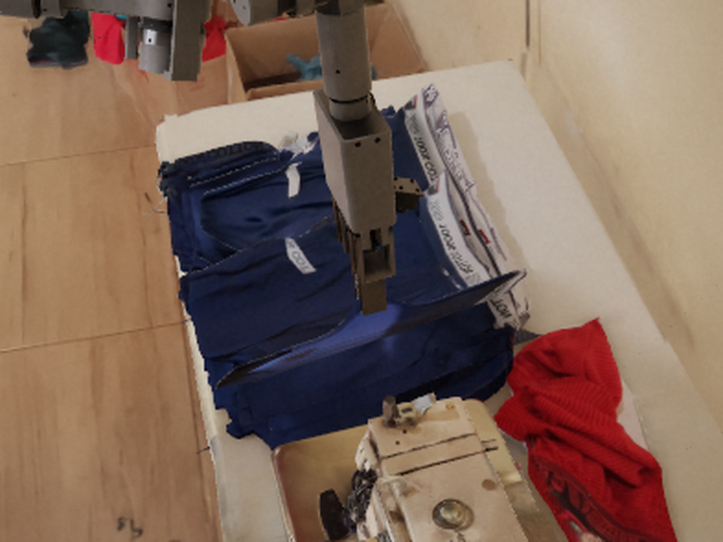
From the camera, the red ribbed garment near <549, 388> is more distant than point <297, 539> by 0.2m.
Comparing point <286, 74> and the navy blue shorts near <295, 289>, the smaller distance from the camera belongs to the navy blue shorts near <295, 289>.
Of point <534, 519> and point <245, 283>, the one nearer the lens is point <534, 519>.
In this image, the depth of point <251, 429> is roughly 1.3m.
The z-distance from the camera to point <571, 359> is 1.3m.
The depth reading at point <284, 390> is 1.3m.
